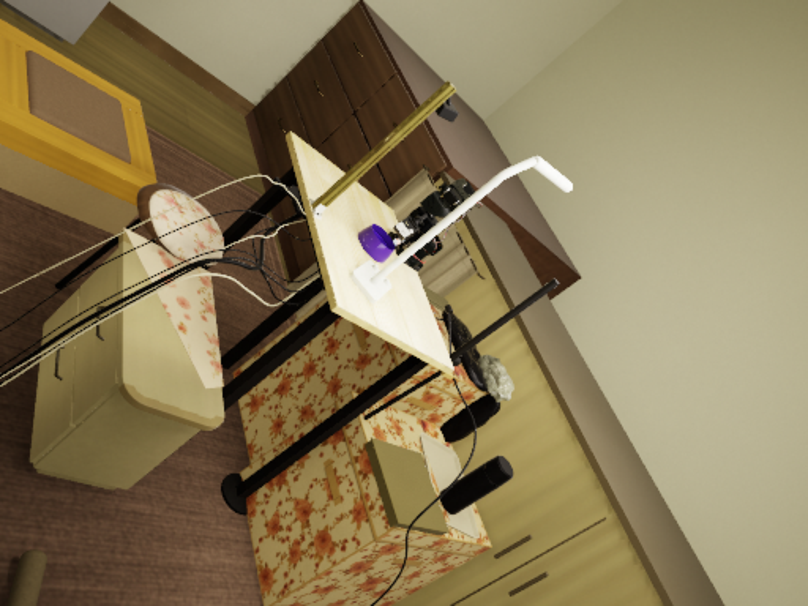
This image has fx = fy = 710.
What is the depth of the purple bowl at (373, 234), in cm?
166.9
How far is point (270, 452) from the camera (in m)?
1.90
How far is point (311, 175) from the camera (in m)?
1.67
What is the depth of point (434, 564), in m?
1.86
